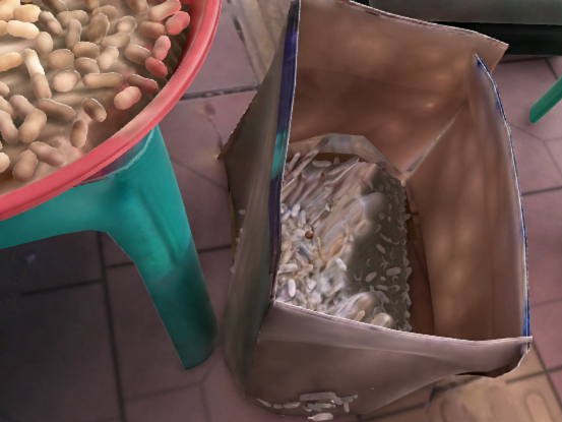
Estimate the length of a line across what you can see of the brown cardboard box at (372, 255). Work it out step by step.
Physical size ≈ 52.2 cm
Opposite edges: (358, 3), (381, 406)
Size in the image = √((381 − 358)² + (406 − 3)²) = 404 px
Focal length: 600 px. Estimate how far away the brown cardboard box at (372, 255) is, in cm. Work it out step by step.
Depth = focal length × physical size ÷ size in the image = 600 × 52.2 ÷ 404 = 77.5 cm
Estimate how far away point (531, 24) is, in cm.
114.6
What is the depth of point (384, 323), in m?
0.814
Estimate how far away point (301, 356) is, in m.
0.690
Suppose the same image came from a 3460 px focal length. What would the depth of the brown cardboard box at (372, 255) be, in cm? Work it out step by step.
Depth = focal length × physical size ÷ size in the image = 3460 × 52.2 ÷ 404 = 447.1 cm
